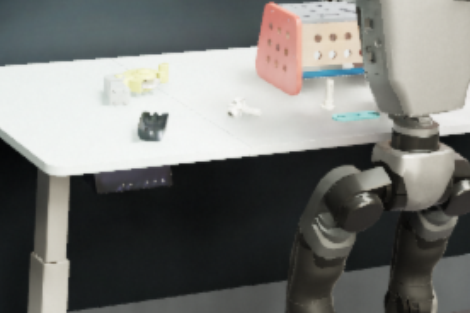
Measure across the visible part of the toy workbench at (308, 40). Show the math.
Actual span ≈ 15.2 cm
Edge pixels: (307, 3), (310, 78)
Span in the image = √((310 - 307)² + (78 - 3)²) = 75 px
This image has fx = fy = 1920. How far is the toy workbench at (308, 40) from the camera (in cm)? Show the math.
Depth = focal length · actual span / span in the image = 1920 · 15.2 / 75 = 389.1 cm
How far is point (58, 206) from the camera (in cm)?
369.0
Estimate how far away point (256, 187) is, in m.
4.336
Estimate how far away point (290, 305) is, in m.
3.685
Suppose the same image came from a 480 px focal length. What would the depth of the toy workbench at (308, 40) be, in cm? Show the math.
Depth = focal length · actual span / span in the image = 480 · 15.2 / 75 = 97.3 cm
